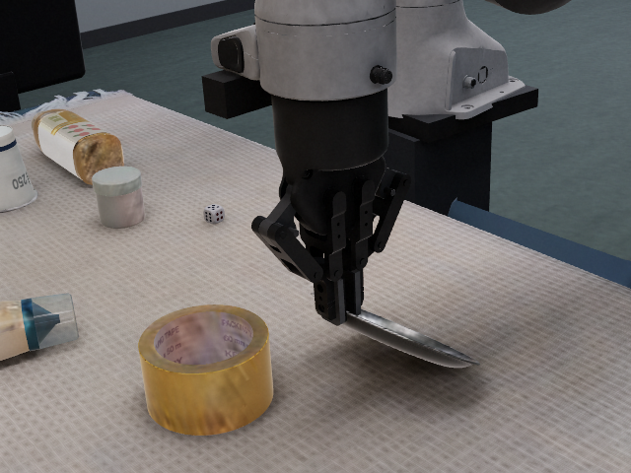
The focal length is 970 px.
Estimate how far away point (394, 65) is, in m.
0.60
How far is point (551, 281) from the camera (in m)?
0.88
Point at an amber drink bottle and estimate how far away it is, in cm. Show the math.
Pixel: (92, 154)
Edges: (63, 166), (92, 124)
Apparent size = √((92 - 63)² + (166 - 124)²) = 51 px
Real size ≈ 6.2 cm
Depth = focal length × real size / apparent size = 970 × 6.2 / 51 = 117.9 cm
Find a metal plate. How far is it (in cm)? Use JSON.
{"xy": [448, 357], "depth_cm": 68.8}
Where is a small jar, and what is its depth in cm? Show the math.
Pixel: (134, 214)
Edges: (98, 212), (143, 205)
Apparent size = √((143 - 98)² + (212 - 205)²) = 46 px
Real size ≈ 4.8 cm
Depth = focal length × real size / apparent size = 970 × 4.8 / 46 = 101.2 cm
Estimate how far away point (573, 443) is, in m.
0.67
